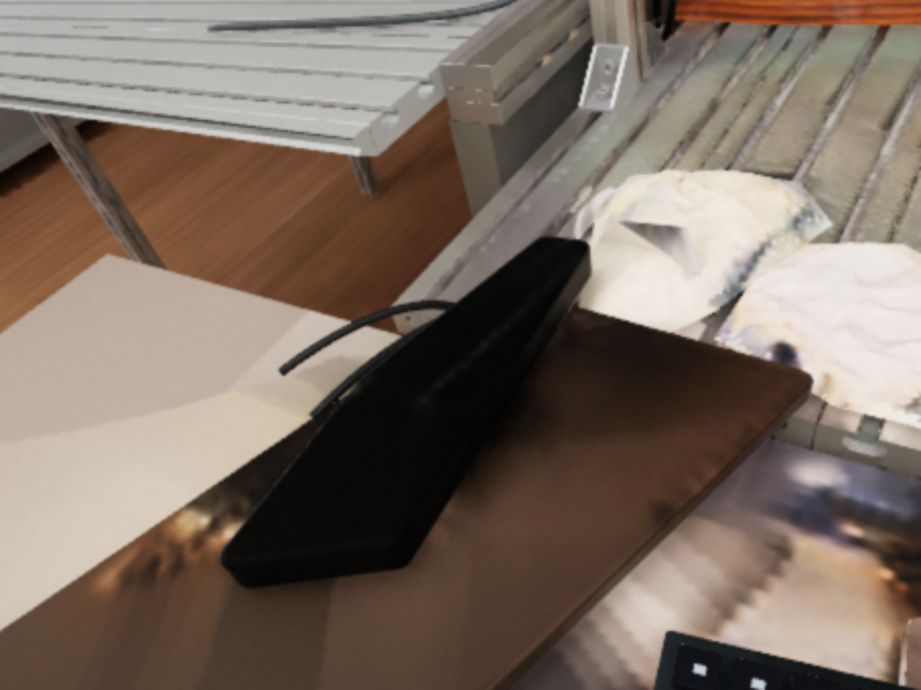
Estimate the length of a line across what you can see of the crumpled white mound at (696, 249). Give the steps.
True size ~ 10.3 cm
Edge pixels: (594, 230), (776, 265)
Size in pixels = sqrt((776 - 594)**2 + (265 - 230)**2) = 185 px
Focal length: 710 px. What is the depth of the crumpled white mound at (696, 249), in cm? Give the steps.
Depth = focal length * true size / size in pixels = 710 * 10.3 / 185 = 39.5 cm
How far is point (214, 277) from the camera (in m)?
1.887
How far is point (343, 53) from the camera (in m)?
0.513
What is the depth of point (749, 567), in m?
0.284
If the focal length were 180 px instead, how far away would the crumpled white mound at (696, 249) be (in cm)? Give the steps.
Depth = focal length * true size / size in pixels = 180 * 10.3 / 185 = 10.0 cm
